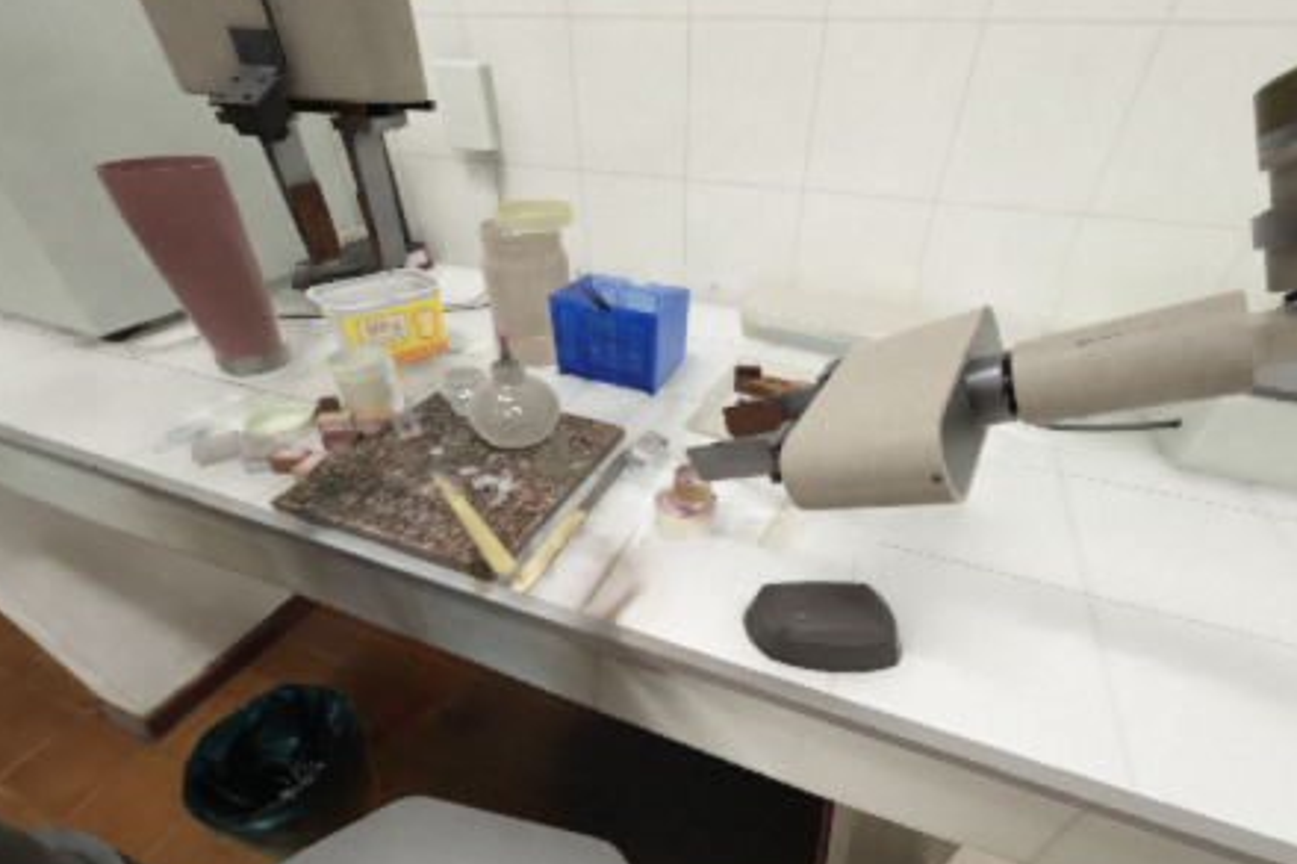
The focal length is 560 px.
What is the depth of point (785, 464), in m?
0.29
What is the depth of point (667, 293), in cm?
62.6
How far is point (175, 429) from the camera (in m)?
0.53
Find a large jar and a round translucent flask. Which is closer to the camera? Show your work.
Large jar: at (511, 299), depth ~ 59.7 cm
Round translucent flask: at (511, 408), depth ~ 47.4 cm
Comparison: 47.4 < 59.7
Closer: round translucent flask
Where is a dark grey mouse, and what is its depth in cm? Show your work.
Pixel: (800, 635)
Edges: (743, 626), (898, 626)
Size in the image = 898 - 743 = 155 px
Physical size ~ 9.4 cm
Distance = focal length * physical size / size in the image = 560 * 9.4 / 155 = 34.0 cm
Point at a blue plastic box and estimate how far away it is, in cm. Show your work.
Pixel: (596, 346)
Edges: (551, 321), (686, 344)
Size in the image = sqrt((686 - 551)**2 + (344 - 321)**2) = 137 px
Physical size ~ 15.3 cm
Distance = focal length * physical size / size in the image = 560 * 15.3 / 137 = 62.5 cm
